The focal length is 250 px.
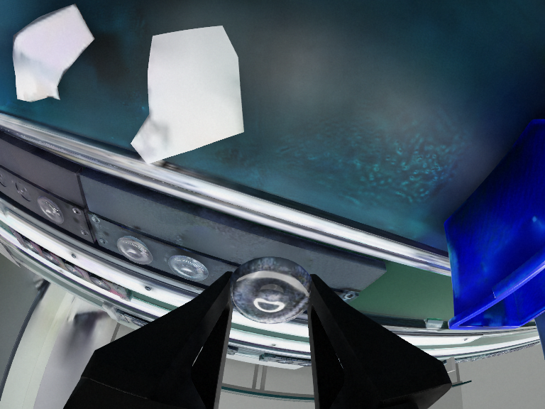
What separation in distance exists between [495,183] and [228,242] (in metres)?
0.201

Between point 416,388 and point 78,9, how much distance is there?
0.695ft

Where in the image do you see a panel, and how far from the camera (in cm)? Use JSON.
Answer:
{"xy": [125, 294], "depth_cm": 31.8}

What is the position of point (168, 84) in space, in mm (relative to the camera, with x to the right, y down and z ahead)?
(-57, -66, 118)

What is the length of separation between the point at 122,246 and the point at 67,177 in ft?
0.261

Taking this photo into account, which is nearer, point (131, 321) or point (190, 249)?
point (190, 249)

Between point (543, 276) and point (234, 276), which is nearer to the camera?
point (234, 276)

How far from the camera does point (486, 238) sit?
4.65 inches

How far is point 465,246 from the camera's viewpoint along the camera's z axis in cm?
13.5

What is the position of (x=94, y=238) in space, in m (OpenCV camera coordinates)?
(-0.190, 0.036, 0.217)

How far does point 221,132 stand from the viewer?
13.8 cm

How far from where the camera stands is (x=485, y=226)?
12.2 centimetres

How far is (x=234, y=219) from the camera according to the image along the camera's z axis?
0.180 meters

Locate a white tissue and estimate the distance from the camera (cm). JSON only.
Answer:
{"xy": [33, 64], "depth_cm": 10.0}

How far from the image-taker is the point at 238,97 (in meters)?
0.122

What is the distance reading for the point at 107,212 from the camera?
18.4 centimetres

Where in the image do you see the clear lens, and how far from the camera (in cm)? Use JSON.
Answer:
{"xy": [272, 290], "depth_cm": 10.2}

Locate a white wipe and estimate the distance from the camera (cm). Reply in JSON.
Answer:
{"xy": [178, 82], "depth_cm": 11.7}

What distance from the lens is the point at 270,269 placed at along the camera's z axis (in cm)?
9.8

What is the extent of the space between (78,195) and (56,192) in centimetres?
3.6
